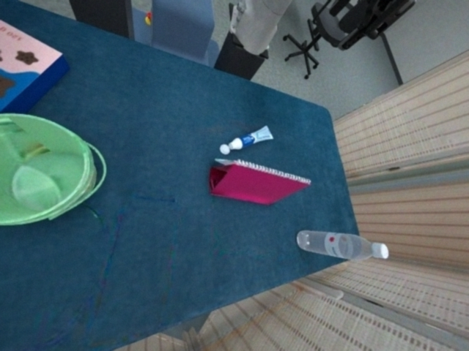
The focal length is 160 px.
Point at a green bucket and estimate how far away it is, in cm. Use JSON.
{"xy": [56, 176], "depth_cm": 30.6}
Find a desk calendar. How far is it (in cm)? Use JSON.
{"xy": [244, 175], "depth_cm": 34.9}
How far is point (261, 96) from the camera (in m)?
0.622
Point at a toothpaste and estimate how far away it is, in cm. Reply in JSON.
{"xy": [259, 135], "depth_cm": 54.2}
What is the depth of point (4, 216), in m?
0.215
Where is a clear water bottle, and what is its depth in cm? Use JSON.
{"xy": [327, 241], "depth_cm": 44.2}
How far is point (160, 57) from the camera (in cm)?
46.4
